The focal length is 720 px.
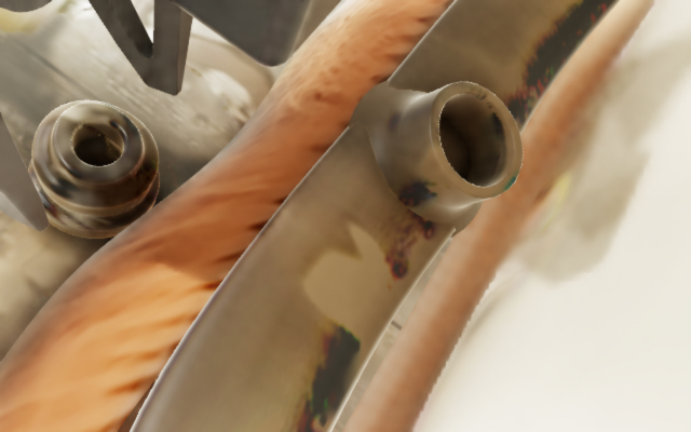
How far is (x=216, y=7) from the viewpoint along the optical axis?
11.2 cm

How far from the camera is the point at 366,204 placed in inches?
8.24

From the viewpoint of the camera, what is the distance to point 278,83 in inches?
11.87

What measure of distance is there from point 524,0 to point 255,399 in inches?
6.72

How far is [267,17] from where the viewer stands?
107 mm

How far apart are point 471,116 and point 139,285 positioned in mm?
113

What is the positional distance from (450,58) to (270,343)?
113 millimetres

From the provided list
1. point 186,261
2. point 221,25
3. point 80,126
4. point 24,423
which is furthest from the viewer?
point 80,126

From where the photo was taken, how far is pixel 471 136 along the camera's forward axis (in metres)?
0.227

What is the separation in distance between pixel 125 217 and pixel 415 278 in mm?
121

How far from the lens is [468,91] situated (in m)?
0.207

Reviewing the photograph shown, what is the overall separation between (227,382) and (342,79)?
0.398 ft

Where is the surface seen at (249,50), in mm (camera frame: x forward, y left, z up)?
(115, 15, 27)

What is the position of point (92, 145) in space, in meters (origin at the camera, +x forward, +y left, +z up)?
(0.265, 0.093, 0.026)

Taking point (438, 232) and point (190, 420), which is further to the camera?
point (438, 232)

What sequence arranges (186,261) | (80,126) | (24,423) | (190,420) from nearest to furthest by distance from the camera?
(190,420)
(24,423)
(186,261)
(80,126)

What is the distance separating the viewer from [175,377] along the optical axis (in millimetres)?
173

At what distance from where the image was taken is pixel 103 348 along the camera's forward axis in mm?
199

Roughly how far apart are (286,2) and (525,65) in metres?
0.169

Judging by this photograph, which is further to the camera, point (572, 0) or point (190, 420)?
point (572, 0)

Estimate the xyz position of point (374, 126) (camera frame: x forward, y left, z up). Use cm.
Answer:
(21.6, -0.9, 2.7)

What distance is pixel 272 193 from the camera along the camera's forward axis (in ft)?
0.723
